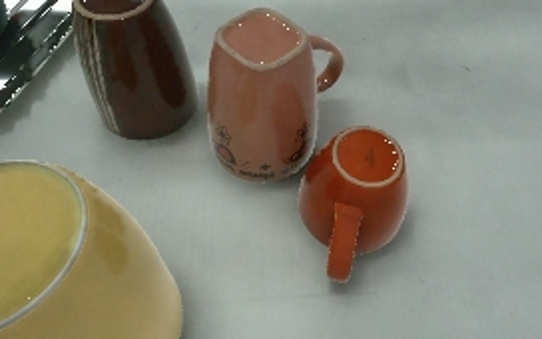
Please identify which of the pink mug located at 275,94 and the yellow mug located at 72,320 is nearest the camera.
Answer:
yellow mug
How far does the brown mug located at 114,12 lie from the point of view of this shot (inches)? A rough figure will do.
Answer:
8
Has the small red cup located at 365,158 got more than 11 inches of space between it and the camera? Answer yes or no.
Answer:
No.
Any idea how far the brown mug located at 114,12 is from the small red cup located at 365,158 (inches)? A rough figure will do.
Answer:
6
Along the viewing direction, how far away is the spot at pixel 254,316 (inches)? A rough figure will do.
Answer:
9
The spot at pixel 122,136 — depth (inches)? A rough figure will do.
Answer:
11
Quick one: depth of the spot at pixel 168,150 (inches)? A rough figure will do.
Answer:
11
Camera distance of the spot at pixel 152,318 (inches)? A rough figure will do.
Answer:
7
